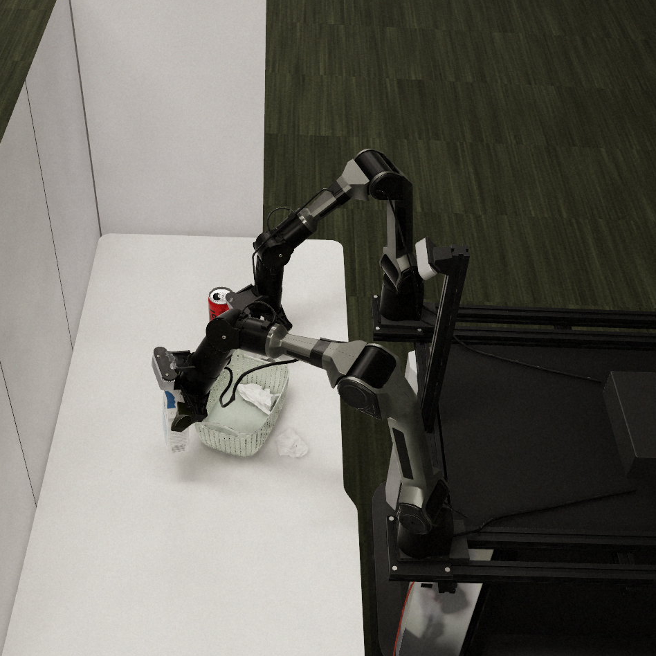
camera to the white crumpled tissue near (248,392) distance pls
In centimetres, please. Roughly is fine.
197
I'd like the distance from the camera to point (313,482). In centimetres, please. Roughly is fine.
186
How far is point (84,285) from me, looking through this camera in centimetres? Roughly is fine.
217
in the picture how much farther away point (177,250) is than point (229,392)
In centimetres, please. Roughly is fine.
32
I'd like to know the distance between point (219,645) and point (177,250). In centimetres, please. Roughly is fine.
103
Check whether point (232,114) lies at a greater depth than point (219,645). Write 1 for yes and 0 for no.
1
